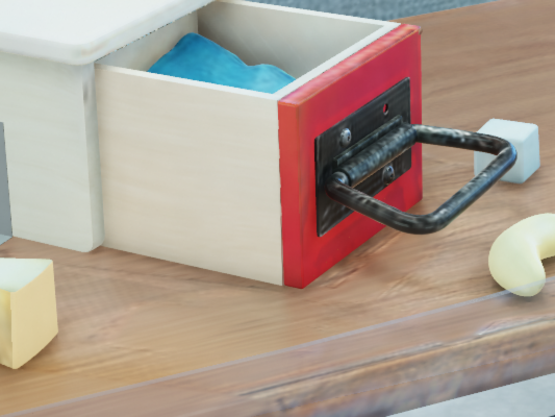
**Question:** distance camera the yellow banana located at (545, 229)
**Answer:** 0.978 metres.

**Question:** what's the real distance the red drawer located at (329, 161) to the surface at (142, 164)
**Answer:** 0.085 metres.

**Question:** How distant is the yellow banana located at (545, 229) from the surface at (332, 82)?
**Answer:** 0.113 metres.

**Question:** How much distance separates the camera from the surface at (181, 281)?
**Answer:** 0.982 metres.

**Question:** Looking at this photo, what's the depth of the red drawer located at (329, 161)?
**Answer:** 0.967 metres.

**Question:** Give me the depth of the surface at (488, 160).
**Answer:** 1.074 metres.

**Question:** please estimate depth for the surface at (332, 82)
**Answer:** 0.961 metres.

